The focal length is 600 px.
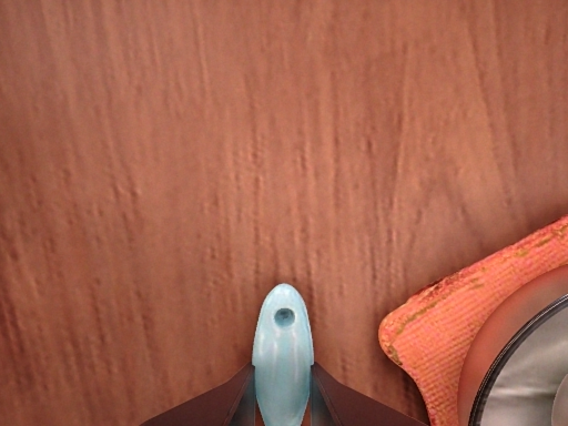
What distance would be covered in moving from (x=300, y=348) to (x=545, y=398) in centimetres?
8.0

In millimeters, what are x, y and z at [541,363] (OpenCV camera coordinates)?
(81, 47, 189)

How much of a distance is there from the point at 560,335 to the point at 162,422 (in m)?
0.13

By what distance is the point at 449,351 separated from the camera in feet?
0.62

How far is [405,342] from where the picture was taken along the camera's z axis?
189 millimetres

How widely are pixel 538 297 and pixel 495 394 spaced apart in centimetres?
4.1

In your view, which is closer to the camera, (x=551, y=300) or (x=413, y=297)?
(x=551, y=300)

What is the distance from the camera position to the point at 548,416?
7.59 inches

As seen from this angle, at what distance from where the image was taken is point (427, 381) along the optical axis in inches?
7.56

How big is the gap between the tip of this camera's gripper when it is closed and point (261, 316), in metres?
0.03

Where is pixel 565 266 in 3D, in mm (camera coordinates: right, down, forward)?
(83, 16, 177)

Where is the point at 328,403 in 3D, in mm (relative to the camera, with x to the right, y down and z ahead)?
(11, 47, 148)

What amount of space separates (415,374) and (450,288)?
0.03m

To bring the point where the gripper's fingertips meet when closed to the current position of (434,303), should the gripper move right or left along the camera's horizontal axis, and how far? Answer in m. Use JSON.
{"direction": "right", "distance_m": 0.047}

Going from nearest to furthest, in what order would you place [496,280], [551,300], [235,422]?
[235,422] → [551,300] → [496,280]

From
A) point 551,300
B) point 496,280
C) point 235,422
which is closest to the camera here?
point 235,422

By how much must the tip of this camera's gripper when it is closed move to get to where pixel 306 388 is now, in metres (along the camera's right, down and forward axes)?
(0.007, 0.001, -0.003)

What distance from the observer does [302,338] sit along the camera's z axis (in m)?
0.19

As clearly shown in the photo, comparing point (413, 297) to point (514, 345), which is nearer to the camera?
point (514, 345)

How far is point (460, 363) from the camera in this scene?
0.19 meters

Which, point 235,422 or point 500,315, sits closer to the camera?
point 235,422

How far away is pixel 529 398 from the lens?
19.1cm

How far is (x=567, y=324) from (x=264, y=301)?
94 millimetres

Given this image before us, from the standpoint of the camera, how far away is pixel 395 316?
0.19 meters

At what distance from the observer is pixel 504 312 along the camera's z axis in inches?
6.91

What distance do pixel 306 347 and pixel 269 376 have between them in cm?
1.5
